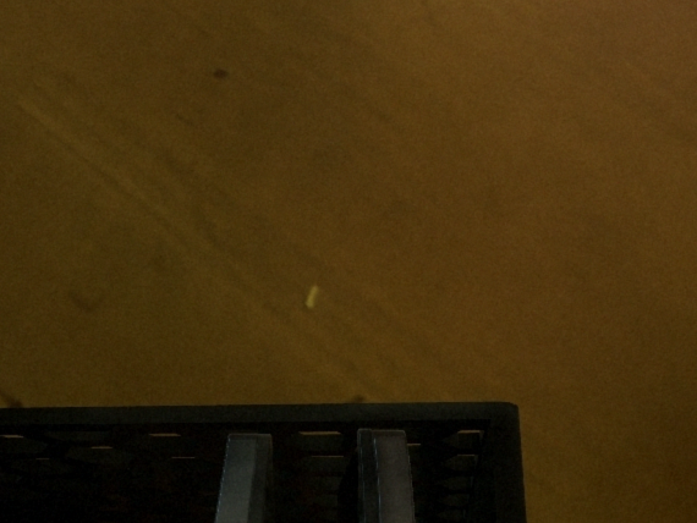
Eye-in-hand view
camera proximity the point at (162,191) vs the point at (84,484) = the point at (84,484)
camera range to the point at (12,197) = 14.2 inches
estimated depth of the point at (629,216) = 13.4 inches
distance the point at (561,242) to the point at (162,191) = 5.7 inches
depth of the point at (371,193) = 13.8 inches
